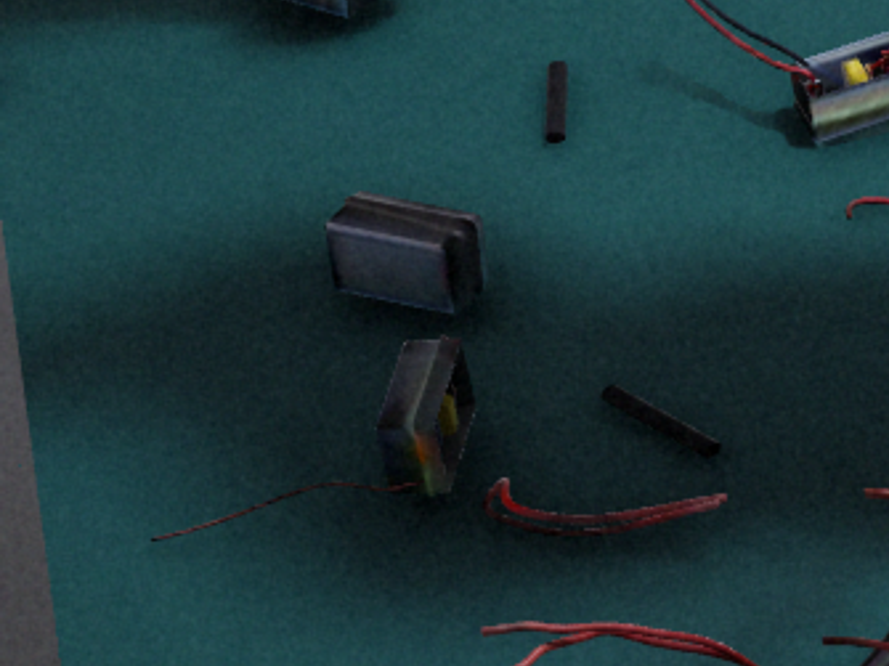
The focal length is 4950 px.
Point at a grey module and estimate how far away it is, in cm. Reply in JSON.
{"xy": [449, 277], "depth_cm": 152.3}
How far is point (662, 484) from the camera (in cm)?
145.3
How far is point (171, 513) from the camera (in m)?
1.458
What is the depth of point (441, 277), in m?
1.524
